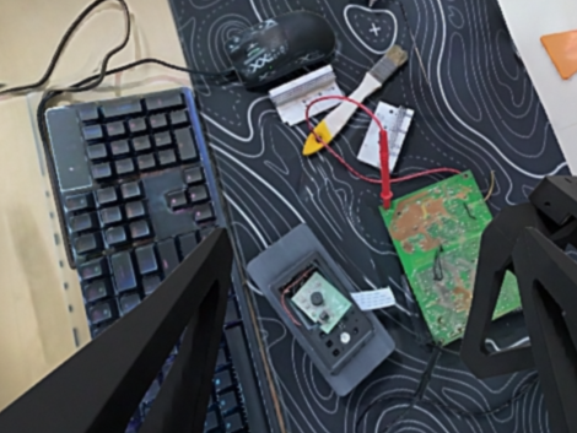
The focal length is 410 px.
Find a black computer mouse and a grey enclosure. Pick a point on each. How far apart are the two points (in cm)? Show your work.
Black computer mouse: at (308, 30), depth ≈ 45.5 cm
Grey enclosure: at (271, 266), depth ≈ 38.7 cm
Difference in the image plane ≈ 24.6 cm
Depth difference = 45.5 − 38.7 = 6.8 cm
Total distance = √(difference in the image plane² + depth difference²) = √(24.6² + 6.8²) = 25.5 cm
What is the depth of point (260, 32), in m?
0.437
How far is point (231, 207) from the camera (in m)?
0.432
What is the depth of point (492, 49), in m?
0.528
